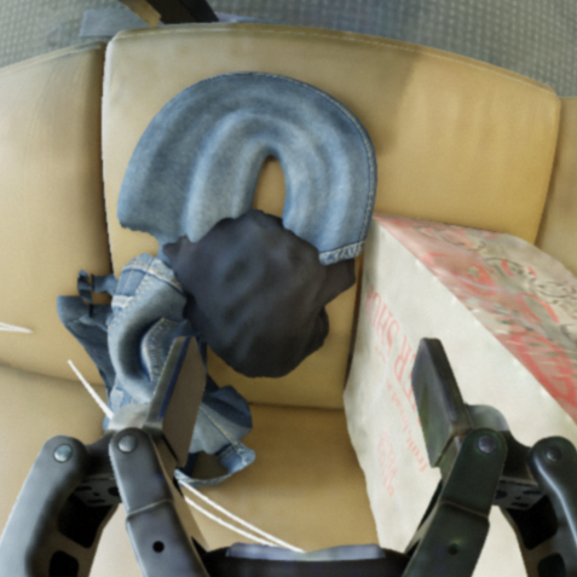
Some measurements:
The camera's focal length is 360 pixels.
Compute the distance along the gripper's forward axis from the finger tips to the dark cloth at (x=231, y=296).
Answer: Approx. 18.0 centimetres.
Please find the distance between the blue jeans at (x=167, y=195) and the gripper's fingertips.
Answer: 27.0 centimetres in a straight line.
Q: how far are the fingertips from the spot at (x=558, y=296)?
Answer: I estimate 26.4 centimetres.
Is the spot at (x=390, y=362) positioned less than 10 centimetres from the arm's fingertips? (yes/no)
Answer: no
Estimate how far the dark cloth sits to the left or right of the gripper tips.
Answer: Maybe 7.4 centimetres to the left.
